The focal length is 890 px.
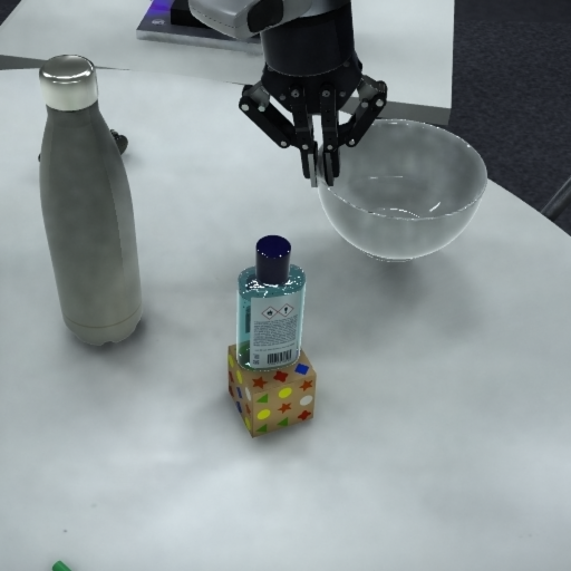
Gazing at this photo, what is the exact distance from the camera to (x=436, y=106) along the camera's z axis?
1071 millimetres

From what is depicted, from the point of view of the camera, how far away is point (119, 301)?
725mm

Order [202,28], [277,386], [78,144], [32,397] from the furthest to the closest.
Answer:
[202,28] > [32,397] > [277,386] > [78,144]

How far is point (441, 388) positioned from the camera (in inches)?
29.27

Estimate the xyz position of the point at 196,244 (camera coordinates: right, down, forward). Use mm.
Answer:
(-86, -40, 862)

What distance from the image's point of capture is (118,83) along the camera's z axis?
1.070 m

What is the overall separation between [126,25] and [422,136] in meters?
0.523

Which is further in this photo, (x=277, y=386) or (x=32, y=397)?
(x=32, y=397)

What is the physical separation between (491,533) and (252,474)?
0.181m

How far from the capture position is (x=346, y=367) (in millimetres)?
756

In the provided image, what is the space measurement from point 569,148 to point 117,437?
191.0 centimetres

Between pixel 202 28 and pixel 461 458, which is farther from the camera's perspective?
pixel 202 28

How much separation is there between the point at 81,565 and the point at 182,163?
18.74 inches

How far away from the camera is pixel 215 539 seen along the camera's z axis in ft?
2.073

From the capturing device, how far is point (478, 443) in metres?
0.704

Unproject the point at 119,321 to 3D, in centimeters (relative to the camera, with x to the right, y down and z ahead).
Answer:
(-13.8, 3.0, 74.0)

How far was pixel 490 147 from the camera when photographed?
7.573 ft
